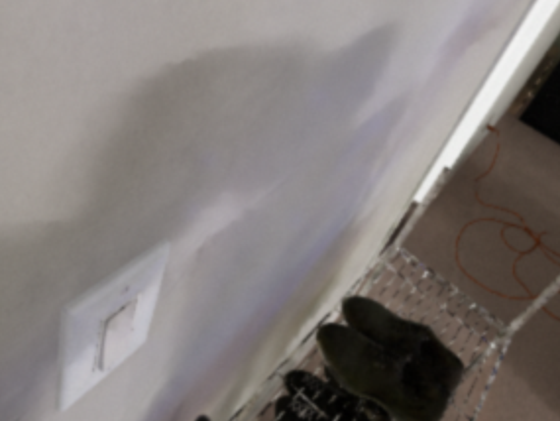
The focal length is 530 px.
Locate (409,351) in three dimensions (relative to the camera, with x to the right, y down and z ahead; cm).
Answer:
(29.5, 31.5, 119.3)

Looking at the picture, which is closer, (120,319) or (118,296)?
(118,296)

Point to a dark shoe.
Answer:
(409, 408)

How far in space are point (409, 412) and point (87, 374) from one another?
0.89 meters

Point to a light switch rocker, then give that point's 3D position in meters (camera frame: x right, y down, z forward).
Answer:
[120, 331], at (-0.108, 0.082, 0.377)

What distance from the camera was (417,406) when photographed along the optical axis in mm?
1104

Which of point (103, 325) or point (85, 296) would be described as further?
point (103, 325)

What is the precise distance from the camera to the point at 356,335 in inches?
46.36

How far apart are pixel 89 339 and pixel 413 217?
119.8 cm

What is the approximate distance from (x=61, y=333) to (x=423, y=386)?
1.00m

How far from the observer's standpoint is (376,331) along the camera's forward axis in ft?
4.01

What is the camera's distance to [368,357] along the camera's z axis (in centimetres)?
113.9

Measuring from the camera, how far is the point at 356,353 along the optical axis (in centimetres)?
114.6

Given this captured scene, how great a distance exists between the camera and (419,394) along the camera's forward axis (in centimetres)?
116.7

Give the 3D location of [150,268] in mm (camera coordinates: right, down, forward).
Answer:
(-84, 37, 355)

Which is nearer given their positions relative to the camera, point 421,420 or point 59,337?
point 59,337

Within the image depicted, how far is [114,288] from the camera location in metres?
0.33

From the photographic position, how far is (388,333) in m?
1.21

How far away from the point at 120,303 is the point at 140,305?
3.2 centimetres
